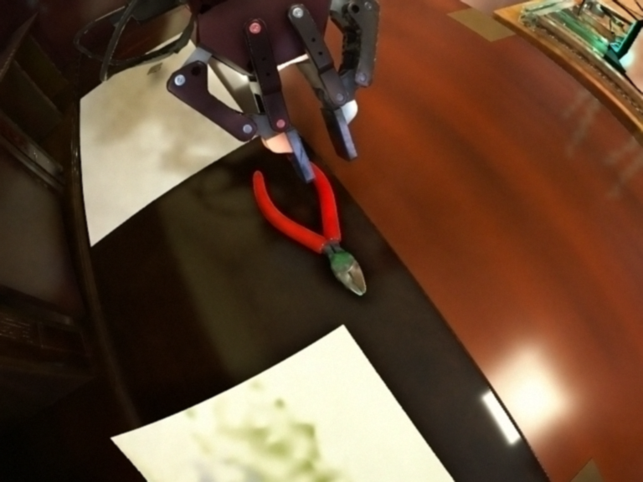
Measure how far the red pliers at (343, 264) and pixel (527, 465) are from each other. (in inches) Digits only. 7.4
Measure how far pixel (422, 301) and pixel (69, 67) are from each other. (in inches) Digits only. 26.6
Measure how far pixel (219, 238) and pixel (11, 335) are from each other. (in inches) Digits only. 6.5
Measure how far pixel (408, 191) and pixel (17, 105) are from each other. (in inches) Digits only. 19.3
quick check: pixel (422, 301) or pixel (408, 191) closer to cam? pixel (422, 301)
